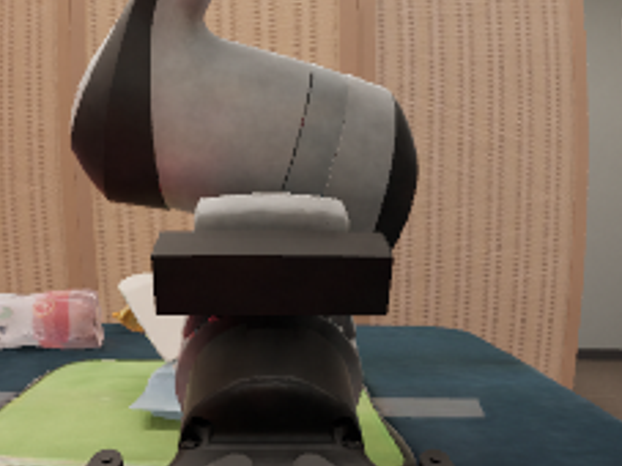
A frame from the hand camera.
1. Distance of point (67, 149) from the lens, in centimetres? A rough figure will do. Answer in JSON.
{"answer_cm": 117}
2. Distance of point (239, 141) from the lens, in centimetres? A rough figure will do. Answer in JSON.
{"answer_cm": 29}
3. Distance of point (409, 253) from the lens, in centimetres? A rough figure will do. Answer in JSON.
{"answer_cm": 117}
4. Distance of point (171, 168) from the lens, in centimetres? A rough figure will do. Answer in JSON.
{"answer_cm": 29}
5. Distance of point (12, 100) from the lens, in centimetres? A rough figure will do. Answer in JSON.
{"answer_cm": 117}
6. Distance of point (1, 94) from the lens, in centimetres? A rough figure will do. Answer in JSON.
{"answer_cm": 117}
